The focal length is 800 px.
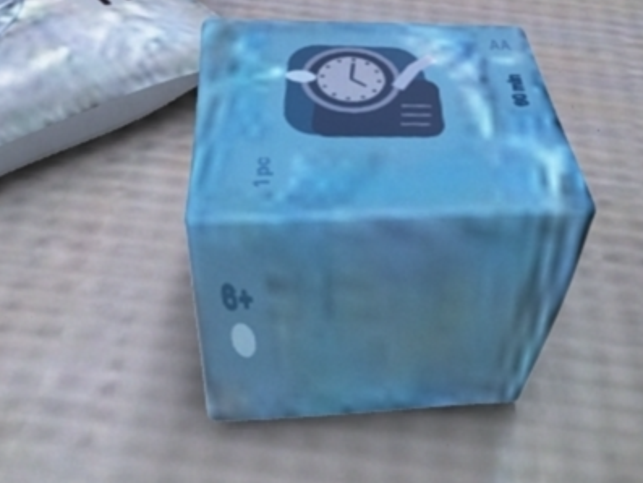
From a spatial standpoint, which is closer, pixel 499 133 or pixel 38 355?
pixel 499 133

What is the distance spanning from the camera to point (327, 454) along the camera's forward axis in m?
0.21

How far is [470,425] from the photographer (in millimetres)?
219

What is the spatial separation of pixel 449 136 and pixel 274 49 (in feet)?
0.17

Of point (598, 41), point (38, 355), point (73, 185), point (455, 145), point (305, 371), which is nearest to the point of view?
point (455, 145)

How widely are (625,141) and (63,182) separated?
0.678 ft

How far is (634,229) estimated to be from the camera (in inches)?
10.61

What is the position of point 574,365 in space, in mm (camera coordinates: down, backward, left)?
(37, -233, -75)

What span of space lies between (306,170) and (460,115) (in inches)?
1.59

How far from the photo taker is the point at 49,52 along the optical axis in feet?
0.86

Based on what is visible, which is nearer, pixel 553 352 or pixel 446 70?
pixel 446 70

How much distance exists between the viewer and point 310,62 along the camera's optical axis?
0.630 feet

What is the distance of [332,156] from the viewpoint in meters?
0.17

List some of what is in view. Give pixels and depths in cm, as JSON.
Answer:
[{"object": "small blue box", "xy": [329, 221], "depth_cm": 16.0}]

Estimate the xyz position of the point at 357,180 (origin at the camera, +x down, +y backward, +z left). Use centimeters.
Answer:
(-1.3, -16.6, -0.8)

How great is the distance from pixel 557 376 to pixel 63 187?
0.561 ft

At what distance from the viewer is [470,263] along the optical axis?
0.17m

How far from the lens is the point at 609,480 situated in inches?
8.25
